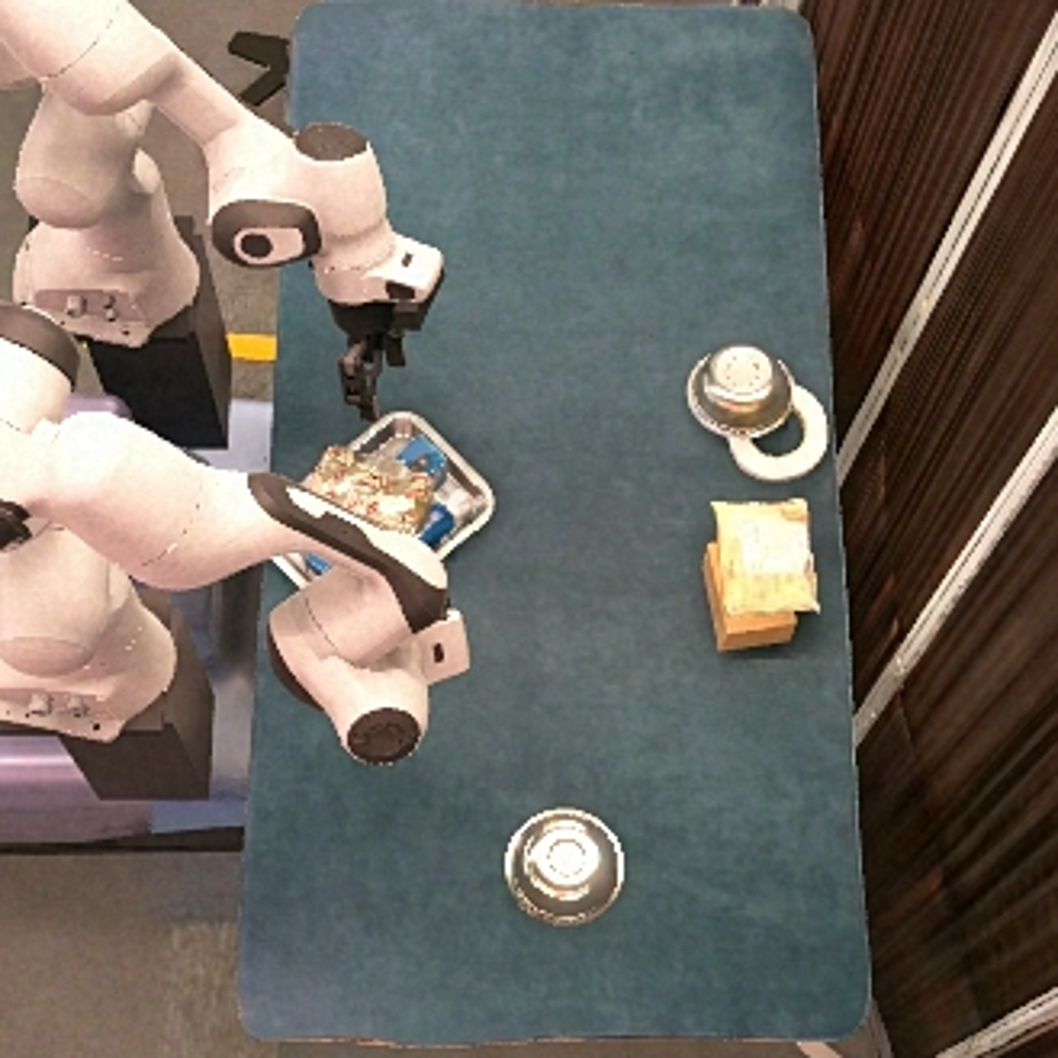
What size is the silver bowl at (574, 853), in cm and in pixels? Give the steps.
True size ≈ 12.9 cm
Edges: (505, 868), (623, 868)
Size in pixels = 623 − 505 = 118 px
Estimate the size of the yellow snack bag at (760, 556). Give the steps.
True size ≈ 10.7 cm
Edges: (717, 561), (809, 551)
Size in pixels = √((809 − 717)² + (561 − 551)²) = 93 px
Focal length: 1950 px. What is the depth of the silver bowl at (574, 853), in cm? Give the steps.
Distance from the camera = focal length × true size / size in pixels = 1950 × 12.9 / 118 = 213.2 cm
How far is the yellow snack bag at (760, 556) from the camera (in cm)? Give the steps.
Distance from the camera = focal length × true size / size in pixels = 1950 × 10.7 / 93 = 224.4 cm
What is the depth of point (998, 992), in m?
2.258
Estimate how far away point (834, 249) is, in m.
2.713
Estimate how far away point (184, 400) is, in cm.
256.6
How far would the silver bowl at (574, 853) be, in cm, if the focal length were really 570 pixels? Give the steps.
Distance from the camera = focal length × true size / size in pixels = 570 × 12.9 / 118 = 62.3 cm
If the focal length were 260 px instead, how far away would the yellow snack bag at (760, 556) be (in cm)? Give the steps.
Distance from the camera = focal length × true size / size in pixels = 260 × 10.7 / 93 = 29.9 cm
